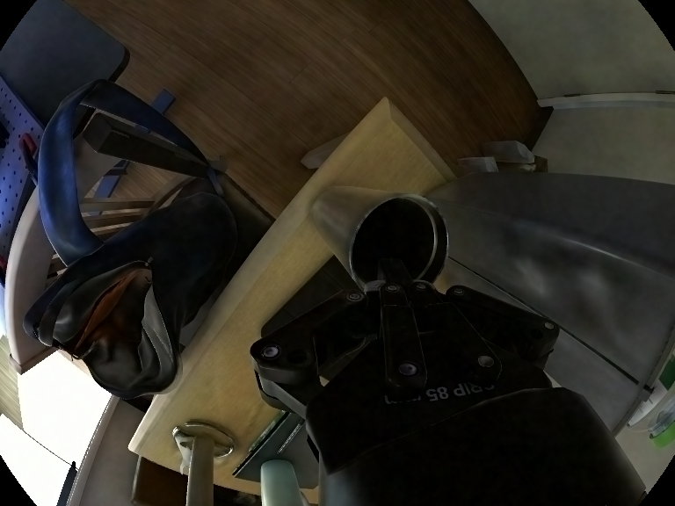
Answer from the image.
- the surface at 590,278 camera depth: 6 inches
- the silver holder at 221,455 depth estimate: 17 inches
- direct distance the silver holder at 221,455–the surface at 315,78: 51 inches
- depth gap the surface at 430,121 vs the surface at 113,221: 30 inches
